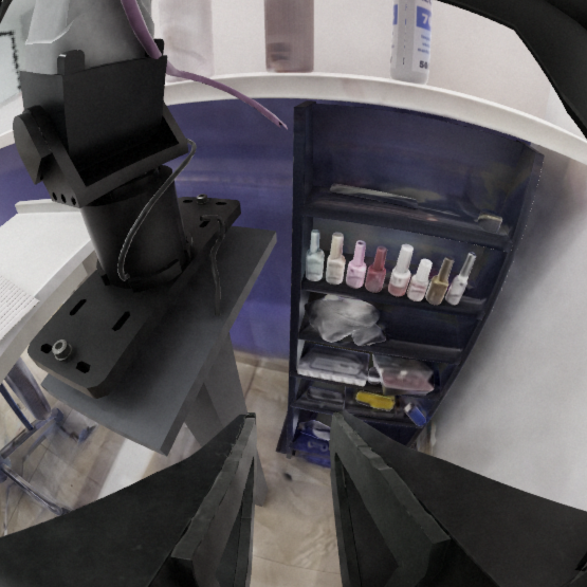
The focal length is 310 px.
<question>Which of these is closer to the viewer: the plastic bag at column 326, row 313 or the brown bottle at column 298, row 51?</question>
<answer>brown bottle</answer>
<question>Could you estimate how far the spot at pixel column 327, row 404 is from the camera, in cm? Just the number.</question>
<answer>63.6</answer>
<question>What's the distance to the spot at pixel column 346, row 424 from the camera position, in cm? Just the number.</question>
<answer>7.3</answer>
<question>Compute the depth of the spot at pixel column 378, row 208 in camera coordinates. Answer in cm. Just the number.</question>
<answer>38.7</answer>
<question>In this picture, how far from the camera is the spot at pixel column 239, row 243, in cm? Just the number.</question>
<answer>26.5</answer>
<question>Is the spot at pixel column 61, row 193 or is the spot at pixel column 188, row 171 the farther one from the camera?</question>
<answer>spot at pixel column 188, row 171</answer>
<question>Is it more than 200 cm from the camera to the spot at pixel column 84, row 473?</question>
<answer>No.</answer>
